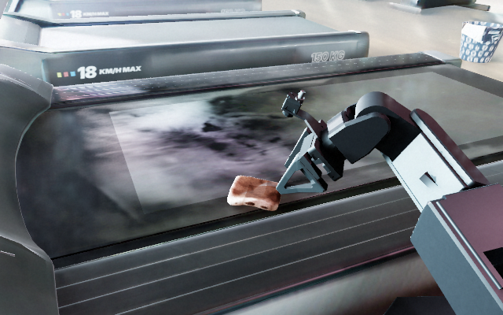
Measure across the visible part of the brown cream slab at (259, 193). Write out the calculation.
True size: about 9.0 cm
Endpoints: (230, 189), (280, 196)
Size in pixels = sqrt((280 - 230)^2 + (196 - 189)^2) = 50 px
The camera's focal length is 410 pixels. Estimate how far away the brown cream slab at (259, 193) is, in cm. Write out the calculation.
Distance = focal length * true size / size in pixels = 410 * 9.0 / 50 = 73.8 cm
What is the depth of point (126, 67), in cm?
169.4
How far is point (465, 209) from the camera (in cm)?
44.5
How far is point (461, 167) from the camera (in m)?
0.489
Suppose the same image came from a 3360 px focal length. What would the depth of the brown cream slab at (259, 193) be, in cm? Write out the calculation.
Distance = focal length * true size / size in pixels = 3360 * 9.0 / 50 = 604.8 cm
